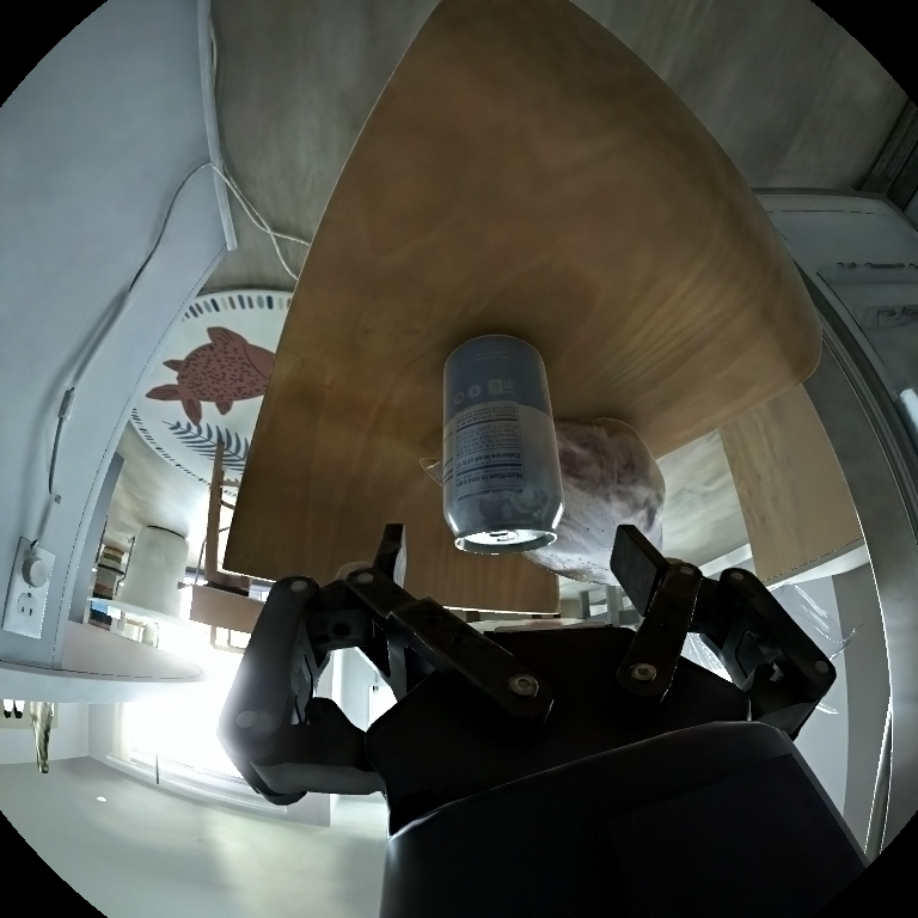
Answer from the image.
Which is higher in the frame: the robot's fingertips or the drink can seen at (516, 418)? The drink can seen at (516, 418)
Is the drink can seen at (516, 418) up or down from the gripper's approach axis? Up
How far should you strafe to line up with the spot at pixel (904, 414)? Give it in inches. 17.4 inches right
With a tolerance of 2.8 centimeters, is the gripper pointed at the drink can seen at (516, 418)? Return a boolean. False
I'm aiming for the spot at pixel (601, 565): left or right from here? Right
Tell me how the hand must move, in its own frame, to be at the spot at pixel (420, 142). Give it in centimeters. 3.7 centimeters left, 16.6 centimeters up and 0.6 centimeters forward
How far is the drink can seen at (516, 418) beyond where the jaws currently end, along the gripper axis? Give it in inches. ~1.9 inches
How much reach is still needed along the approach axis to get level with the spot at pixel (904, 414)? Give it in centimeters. ~6.1 centimeters
